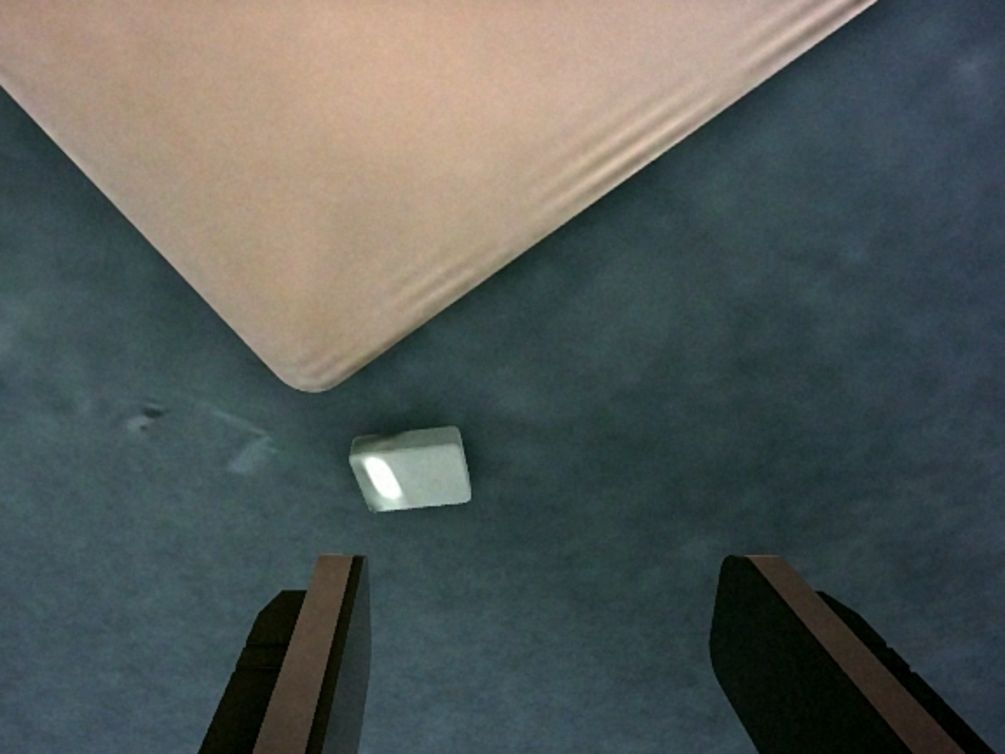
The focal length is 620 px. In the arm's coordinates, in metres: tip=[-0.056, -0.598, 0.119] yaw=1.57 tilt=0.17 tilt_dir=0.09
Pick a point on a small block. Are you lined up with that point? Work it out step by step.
Small block: pixel (400, 459)
Going straight down, the gripper lands at: (495, 380)
Gap right in the picture: about -0.025 m
Gap up in the picture: about -0.018 m
Picture right, in the arm's axes = (cos(yaw), sin(yaw)) = (cos(1.57), sin(1.57)) = (0.001, 1.000)
Picture up, in the arm's axes = (-sin(yaw), cos(yaw)) = (-1.000, 0.001)
Move = gap right * picture right + gap up * picture up = -0.025 * (0.001, 1.000) + (-0.018) * (-1.000, 0.001) = (0.018, -0.025) m
Goal = tip + move = (-0.056, -0.598) + (0.018, -0.025) = (-0.038, -0.623) m
Length of the move = sqrt(0.018^2 + (-0.025)^2) = 0.031 m
Lined up (within 0.02 m)? 0.031 >= 0.02, so no
